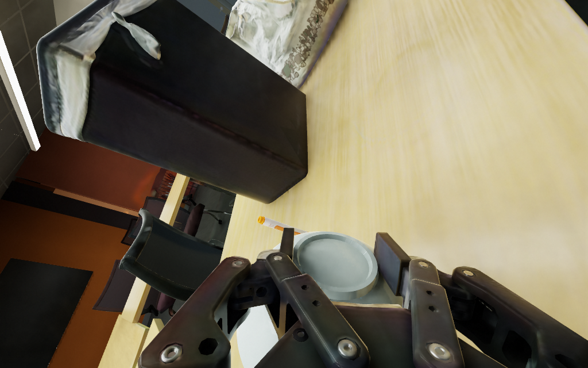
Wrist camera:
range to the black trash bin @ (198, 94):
401 mm
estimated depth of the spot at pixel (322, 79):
597 mm
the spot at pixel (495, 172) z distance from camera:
224 mm
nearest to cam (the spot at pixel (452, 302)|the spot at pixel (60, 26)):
the spot at pixel (452, 302)
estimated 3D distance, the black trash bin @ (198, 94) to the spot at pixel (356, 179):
290 mm
